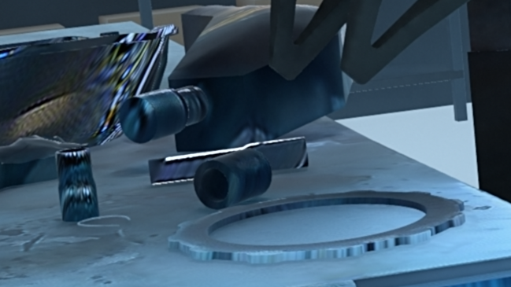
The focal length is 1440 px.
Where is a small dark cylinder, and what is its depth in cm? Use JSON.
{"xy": [242, 167], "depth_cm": 66.8}
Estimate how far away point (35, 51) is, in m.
0.880
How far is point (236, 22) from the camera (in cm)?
92.0
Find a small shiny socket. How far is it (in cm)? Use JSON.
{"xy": [69, 172], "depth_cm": 67.2}
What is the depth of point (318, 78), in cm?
86.5
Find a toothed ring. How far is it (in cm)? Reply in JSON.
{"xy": [186, 240], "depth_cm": 58.8}
